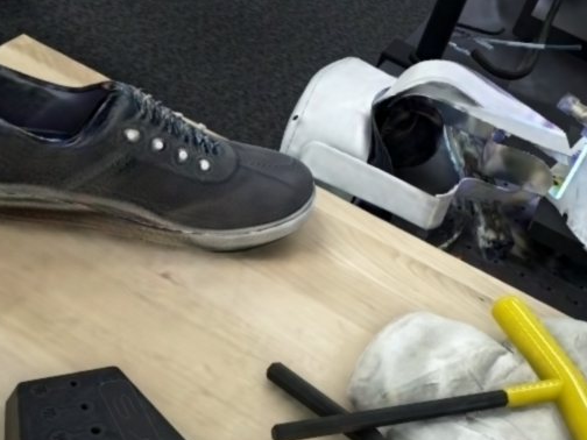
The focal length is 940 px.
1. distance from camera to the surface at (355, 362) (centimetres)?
The surface at (355, 362) sits about 53.0 cm away.
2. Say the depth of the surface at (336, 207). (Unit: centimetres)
Estimated at 63.7 cm.
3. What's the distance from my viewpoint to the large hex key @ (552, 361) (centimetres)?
It's about 52.3 cm away.
